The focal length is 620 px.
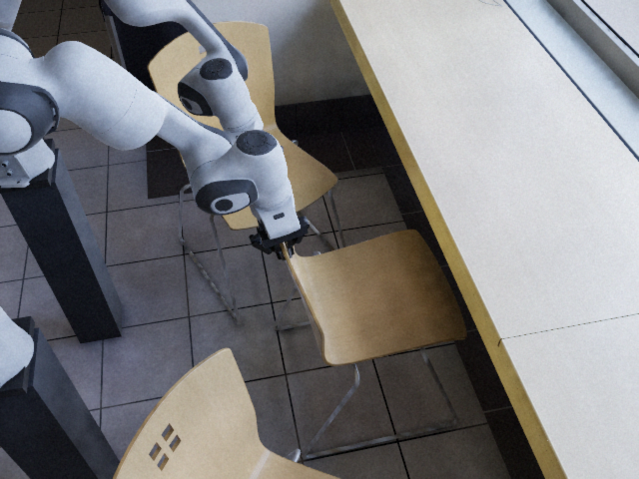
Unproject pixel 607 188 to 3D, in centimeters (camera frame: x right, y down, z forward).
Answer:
(74.3, -13.3, 159.0)

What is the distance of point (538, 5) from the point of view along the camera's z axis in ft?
7.316

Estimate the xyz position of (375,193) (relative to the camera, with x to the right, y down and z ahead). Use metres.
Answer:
(0.241, -0.199, 2.637)

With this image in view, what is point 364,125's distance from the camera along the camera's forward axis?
291.5 centimetres

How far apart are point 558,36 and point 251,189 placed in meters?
1.485

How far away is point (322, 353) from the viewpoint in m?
1.526

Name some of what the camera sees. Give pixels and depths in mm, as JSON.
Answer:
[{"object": "brown wooden chair", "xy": [410, 306], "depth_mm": 1683}]

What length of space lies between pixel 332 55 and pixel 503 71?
0.881 meters

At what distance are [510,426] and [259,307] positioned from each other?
3.072 feet

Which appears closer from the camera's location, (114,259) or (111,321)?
(111,321)

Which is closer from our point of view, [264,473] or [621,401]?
[621,401]

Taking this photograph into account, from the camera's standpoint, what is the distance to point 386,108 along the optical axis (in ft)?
6.103

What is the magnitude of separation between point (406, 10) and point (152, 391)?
1.585m

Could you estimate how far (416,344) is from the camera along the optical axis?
5.270 ft

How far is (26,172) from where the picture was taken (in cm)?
155.8

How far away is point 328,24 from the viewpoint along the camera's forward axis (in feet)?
8.205

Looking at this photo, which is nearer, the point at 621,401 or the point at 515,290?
the point at 621,401

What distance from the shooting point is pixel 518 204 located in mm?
1551
